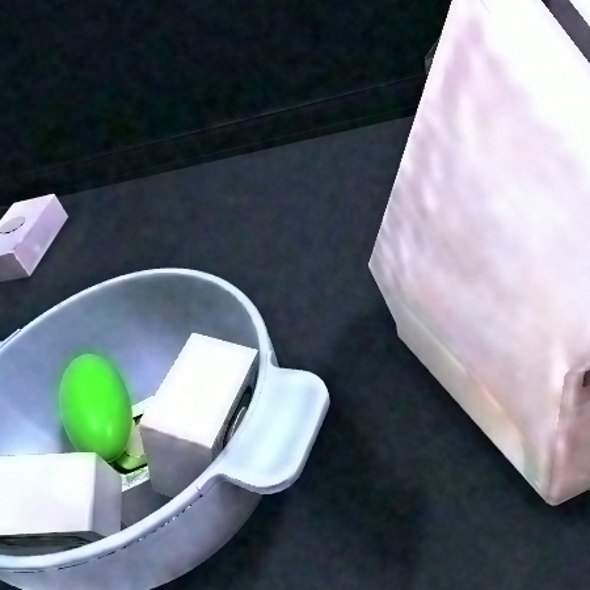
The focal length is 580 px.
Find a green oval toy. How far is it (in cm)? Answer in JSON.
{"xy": [88, 408], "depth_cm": 19.4}
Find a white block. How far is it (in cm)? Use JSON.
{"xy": [11, 251], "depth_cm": 36.2}
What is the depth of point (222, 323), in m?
0.22
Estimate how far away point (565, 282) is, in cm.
11.0
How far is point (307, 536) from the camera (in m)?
0.19
